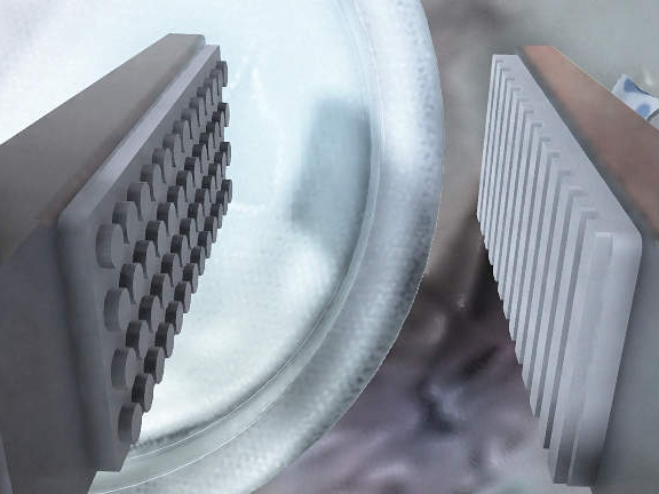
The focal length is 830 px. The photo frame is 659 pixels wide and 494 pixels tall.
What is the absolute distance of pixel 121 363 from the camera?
0.203ft

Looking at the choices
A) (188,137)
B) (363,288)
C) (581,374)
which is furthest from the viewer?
(363,288)

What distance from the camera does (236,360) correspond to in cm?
14.1

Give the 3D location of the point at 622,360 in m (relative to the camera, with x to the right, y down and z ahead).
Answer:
(0.021, 0.008, 0.057)

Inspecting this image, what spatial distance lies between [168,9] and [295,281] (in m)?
0.049

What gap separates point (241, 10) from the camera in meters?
0.135

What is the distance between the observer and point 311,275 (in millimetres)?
139

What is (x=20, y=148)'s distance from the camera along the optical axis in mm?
65

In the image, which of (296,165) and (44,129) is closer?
(44,129)

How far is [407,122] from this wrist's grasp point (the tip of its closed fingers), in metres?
0.024

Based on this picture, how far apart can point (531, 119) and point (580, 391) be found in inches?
1.11

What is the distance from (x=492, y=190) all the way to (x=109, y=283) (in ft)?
0.172

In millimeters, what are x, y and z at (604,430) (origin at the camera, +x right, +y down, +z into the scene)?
(20, 14, 61)

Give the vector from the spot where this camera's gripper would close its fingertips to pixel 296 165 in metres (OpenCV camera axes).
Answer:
(-0.009, 0.001, 0.031)

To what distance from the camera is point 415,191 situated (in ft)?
0.422

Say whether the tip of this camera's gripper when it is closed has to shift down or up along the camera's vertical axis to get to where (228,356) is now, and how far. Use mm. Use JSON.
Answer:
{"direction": "down", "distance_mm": 33}

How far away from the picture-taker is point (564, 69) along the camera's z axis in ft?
0.299

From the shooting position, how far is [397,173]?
12.9cm

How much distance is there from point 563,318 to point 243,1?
0.091 meters

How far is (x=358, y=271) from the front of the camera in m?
0.131

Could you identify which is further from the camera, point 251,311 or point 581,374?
point 251,311

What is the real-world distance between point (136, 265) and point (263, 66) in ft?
0.256

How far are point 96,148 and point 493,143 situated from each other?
0.051m

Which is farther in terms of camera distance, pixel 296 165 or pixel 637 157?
pixel 296 165

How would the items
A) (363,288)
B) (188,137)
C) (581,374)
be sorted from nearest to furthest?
(581,374)
(188,137)
(363,288)

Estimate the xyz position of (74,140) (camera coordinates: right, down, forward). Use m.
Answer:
(-0.020, -0.008, 0.067)

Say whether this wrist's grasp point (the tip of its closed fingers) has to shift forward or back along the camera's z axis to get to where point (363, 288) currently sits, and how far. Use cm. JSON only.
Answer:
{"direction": "forward", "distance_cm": 2.5}
